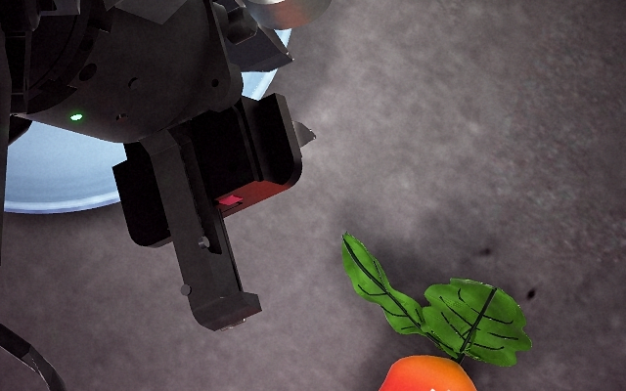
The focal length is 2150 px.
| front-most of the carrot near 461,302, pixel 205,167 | Pixel 205,167. |
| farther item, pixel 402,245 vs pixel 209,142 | Pixel 402,245. |
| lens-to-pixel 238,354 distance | 828 mm. |
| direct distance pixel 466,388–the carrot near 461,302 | 32 mm. |
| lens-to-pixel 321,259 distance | 842 mm. |
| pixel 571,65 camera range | 873 mm. |
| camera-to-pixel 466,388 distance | 784 mm. |
